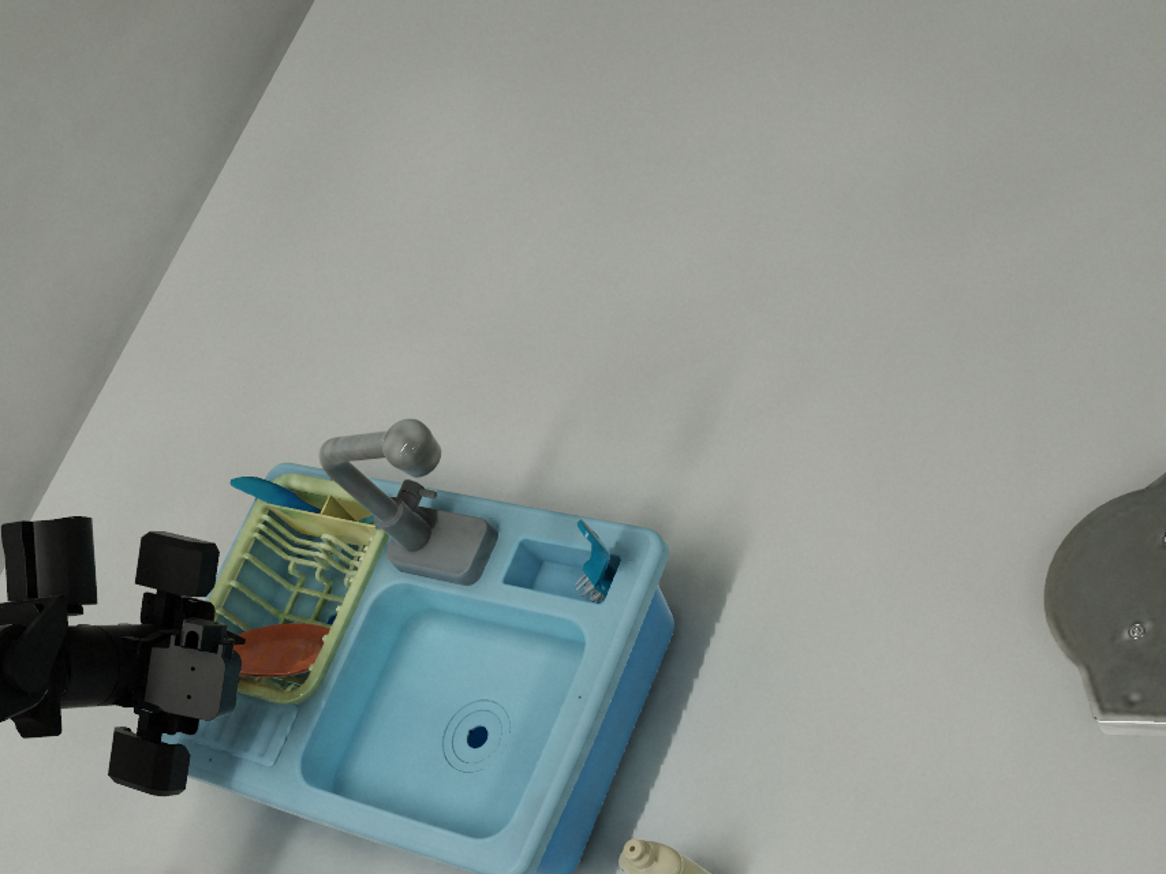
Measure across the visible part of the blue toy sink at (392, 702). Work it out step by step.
Physical span ≈ 26.9 cm
Endpoints: (341, 831), (475, 497)
Span in the image = √((475 - 341)² + (831 - 497)²) = 360 px
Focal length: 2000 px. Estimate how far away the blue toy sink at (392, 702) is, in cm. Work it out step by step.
Depth = focal length × physical span / span in the image = 2000 × 26.9 / 360 = 149.4 cm
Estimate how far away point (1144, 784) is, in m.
1.241
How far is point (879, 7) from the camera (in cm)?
166.0
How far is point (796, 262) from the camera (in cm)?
158.0
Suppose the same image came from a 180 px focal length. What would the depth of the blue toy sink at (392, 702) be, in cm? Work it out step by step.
Depth = focal length × physical span / span in the image = 180 × 26.9 / 360 = 13.4 cm
